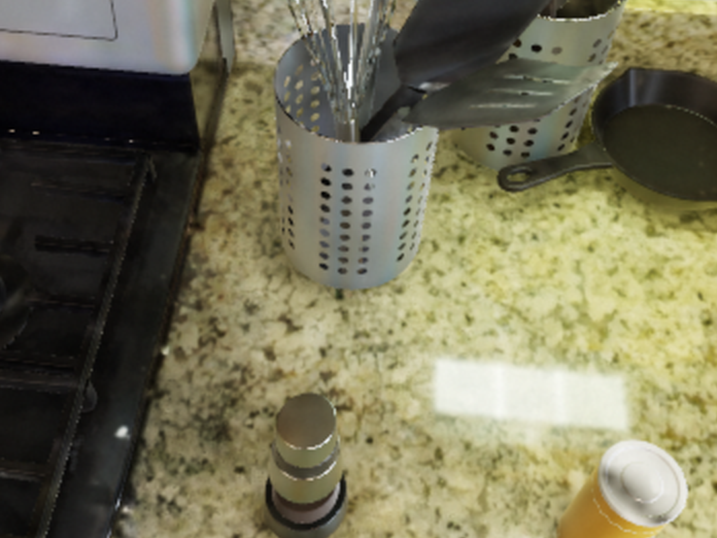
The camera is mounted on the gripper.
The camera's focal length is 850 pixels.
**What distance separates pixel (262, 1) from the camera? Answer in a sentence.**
Pixel (262, 1) is at a depth of 77.5 centimetres.

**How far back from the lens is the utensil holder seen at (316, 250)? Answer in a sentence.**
The utensil holder seen at (316, 250) lies at roughly 65.9 centimetres from the camera.

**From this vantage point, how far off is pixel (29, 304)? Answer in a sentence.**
Looking through the camera, pixel (29, 304) is about 62.5 centimetres away.

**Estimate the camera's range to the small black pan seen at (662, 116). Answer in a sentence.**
The distance between the lens and the small black pan seen at (662, 116) is 81.6 centimetres.

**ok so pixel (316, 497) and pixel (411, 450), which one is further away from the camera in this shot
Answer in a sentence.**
As for pixel (316, 497) and pixel (411, 450), the farther away is pixel (411, 450).

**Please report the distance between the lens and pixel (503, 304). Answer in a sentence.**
The range from the camera to pixel (503, 304) is 69.7 centimetres.

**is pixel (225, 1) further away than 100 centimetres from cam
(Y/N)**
N

